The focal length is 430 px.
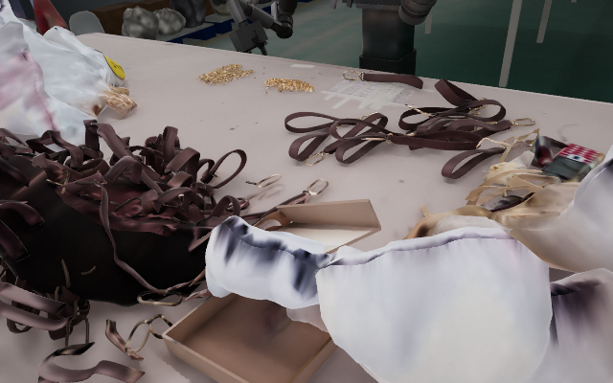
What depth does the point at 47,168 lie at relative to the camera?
573 millimetres

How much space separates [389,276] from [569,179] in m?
0.53

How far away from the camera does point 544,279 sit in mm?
262

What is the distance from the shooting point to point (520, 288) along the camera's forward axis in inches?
9.76

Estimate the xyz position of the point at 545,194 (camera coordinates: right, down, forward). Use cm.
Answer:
(28.1, 0.4, 50.0)

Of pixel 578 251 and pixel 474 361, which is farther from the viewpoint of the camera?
pixel 578 251

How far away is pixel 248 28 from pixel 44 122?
102.7cm

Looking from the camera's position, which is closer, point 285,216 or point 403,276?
point 403,276

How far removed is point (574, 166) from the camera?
0.68m

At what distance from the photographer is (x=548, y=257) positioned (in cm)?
43.5

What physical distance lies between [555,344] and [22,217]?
580 millimetres

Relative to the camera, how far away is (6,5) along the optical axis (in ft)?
3.19

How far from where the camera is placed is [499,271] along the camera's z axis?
0.847 feet

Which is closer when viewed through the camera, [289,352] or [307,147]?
[289,352]

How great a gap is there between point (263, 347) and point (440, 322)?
250 millimetres

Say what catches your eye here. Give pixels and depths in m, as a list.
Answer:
- brown loop strap [400, 78]: 1.041 m
- white plastic packaging [249, 269]: 0.400 m

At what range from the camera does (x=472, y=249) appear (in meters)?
0.27

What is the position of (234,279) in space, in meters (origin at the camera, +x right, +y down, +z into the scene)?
(-0.068, 0.082, 0.399)
